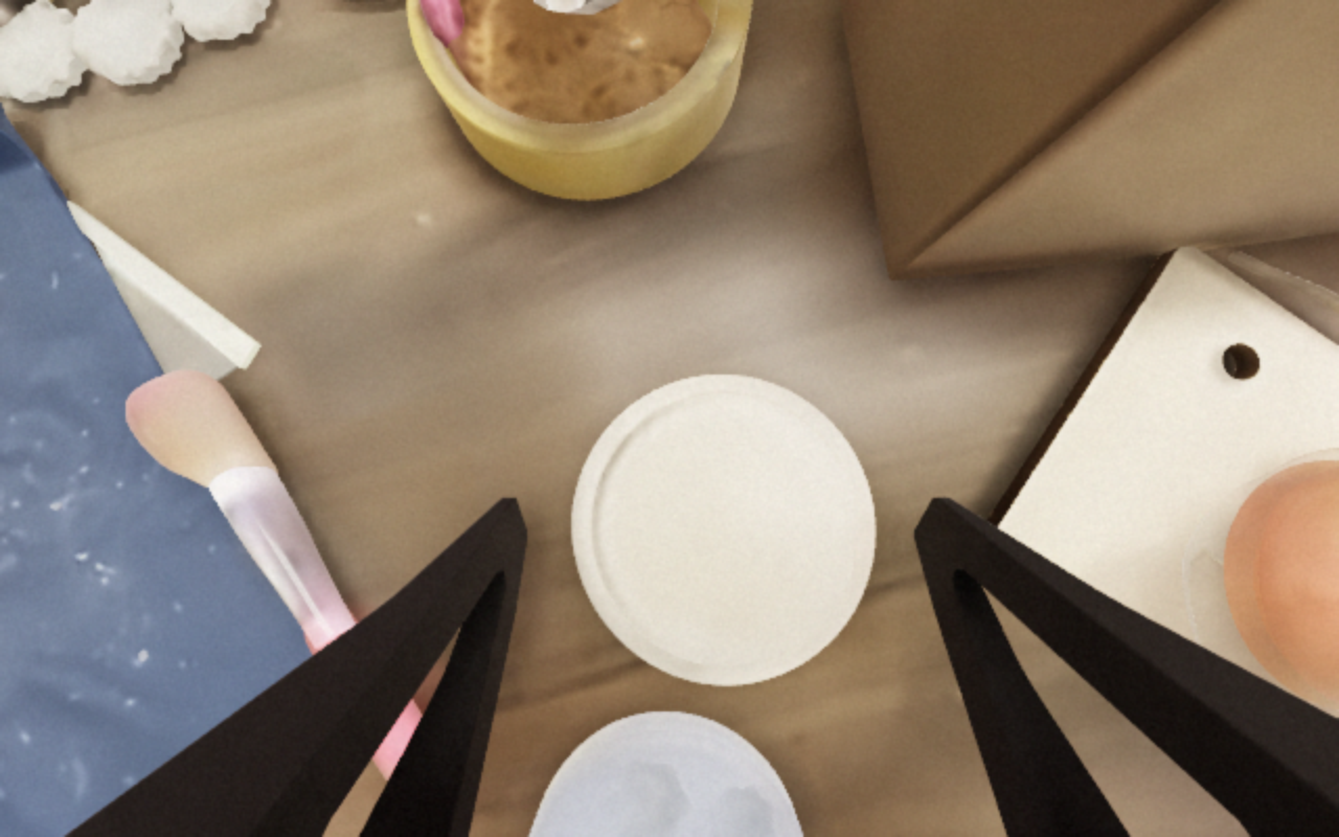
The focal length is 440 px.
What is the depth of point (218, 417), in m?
0.112
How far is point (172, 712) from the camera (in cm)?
11.6
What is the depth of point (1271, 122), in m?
0.074
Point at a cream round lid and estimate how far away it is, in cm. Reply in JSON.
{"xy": [747, 471], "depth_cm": 11.5}
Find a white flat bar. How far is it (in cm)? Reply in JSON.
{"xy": [206, 331], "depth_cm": 12.5}
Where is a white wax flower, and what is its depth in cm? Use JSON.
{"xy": [99, 30], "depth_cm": 13.1}
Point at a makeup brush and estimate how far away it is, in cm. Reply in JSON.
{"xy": [195, 430], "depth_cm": 10.9}
